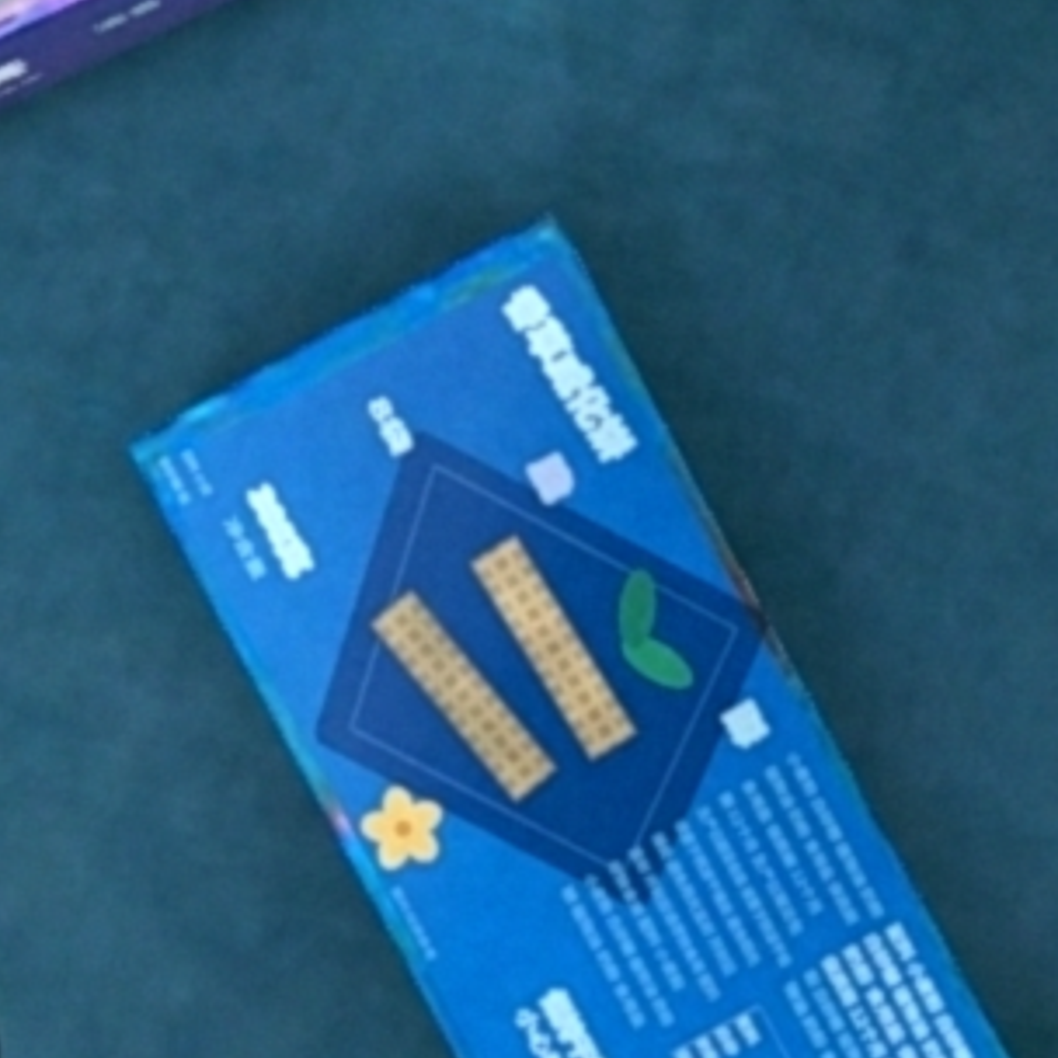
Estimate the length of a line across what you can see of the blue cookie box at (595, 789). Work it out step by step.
Physical size ≈ 9.7 cm
Edge pixels: (376, 907), (800, 679)
Size in the image = sqrt((800 - 376)^2 + (907 - 679)^2) = 481 px
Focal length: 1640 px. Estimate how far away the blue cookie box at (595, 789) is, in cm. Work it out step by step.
Distance = focal length * physical size / size in the image = 1640 * 9.7 / 481 = 33.1 cm
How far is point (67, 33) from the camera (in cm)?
34.8
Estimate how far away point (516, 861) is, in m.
0.330
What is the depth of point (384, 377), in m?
0.331
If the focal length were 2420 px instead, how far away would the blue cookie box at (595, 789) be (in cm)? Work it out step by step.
Distance = focal length * physical size / size in the image = 2420 * 9.7 / 481 = 48.8 cm
